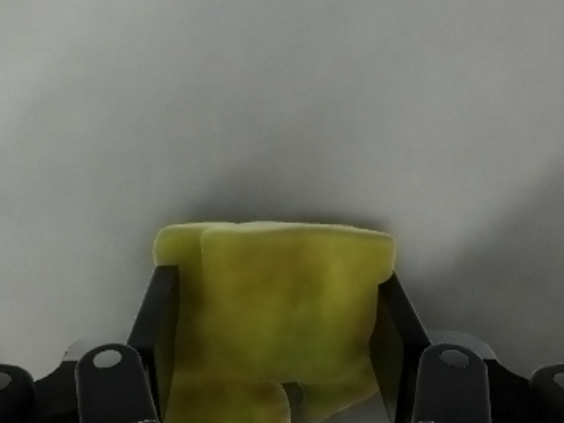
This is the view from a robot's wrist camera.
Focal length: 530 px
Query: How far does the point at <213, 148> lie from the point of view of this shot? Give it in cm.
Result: Roughly 16.5 cm.
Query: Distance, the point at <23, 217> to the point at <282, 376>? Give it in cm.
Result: It comes to 10.6 cm.
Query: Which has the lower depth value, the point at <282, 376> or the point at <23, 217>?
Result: The point at <282, 376> is closer to the camera.
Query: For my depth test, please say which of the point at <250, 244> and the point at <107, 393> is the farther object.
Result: That's the point at <250, 244>.
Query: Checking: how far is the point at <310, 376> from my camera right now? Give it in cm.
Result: Close to 13.4 cm.
